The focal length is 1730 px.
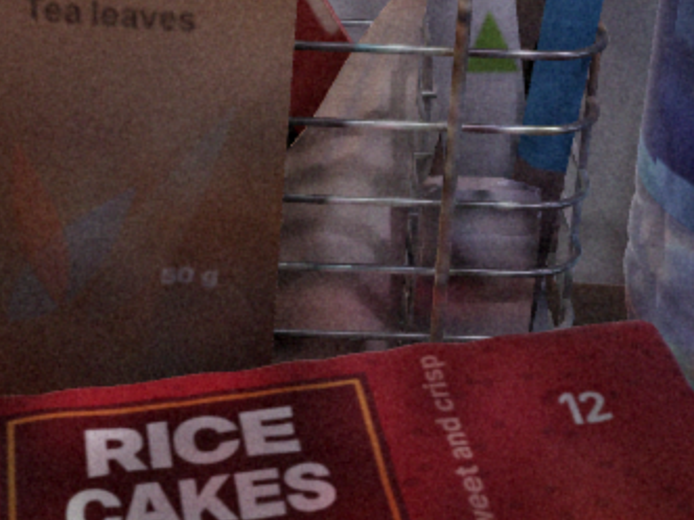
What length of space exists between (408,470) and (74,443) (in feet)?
0.279

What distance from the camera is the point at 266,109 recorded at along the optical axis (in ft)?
1.498

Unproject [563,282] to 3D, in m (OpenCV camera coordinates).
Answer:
(0.066, 0.007, 0.530)

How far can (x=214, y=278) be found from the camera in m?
0.477

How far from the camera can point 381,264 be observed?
0.497m

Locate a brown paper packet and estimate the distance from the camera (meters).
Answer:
(113, 274), 0.474 meters

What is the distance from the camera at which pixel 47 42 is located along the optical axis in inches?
17.72

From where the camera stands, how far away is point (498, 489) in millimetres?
423

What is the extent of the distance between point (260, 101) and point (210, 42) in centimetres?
2.0

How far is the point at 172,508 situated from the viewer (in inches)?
16.50

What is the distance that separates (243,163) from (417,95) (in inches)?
2.41

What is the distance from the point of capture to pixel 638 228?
0.528 m

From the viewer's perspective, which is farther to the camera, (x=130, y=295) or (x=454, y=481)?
(x=130, y=295)

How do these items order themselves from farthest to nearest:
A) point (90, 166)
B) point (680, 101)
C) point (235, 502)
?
point (680, 101) → point (90, 166) → point (235, 502)

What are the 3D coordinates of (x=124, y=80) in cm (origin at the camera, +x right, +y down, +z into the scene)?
(-5.8, -4.7, 45.3)

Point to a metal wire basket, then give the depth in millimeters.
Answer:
[389, 49], 465 millimeters

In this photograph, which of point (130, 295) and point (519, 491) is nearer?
point (519, 491)

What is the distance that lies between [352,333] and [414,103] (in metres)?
0.070

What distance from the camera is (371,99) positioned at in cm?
48.2
